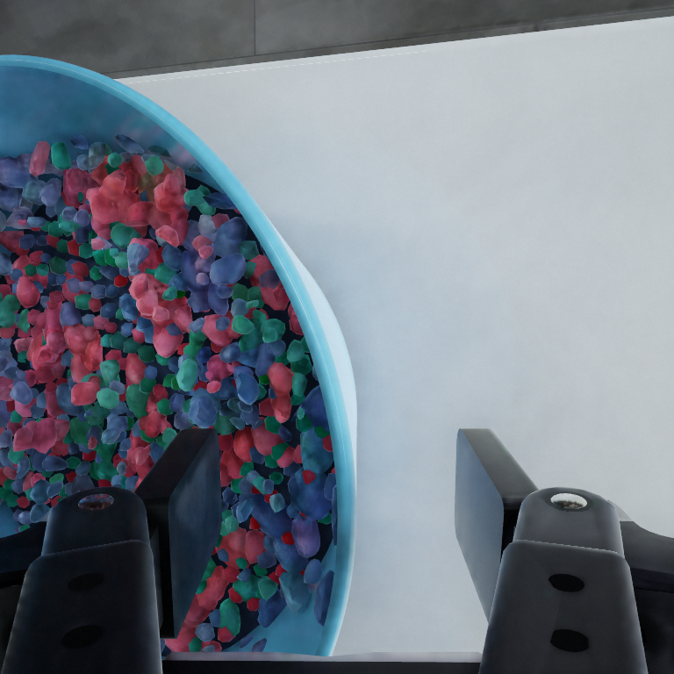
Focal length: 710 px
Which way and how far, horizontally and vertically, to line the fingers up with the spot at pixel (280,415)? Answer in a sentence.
Move 0.5 inches left and 0.1 inches up.
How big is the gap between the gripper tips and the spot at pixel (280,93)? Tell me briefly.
4.4 inches in a straight line.
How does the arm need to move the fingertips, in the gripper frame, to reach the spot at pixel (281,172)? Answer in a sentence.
Shift 0.6 inches left, 2.5 inches up and 2.8 inches forward.
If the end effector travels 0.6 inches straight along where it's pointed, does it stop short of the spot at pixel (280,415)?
yes
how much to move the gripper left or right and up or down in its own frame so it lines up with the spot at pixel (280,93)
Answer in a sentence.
To center the spot at pixel (280,93) on the tool axis, the gripper moves 0.6 inches left and 3.3 inches up.
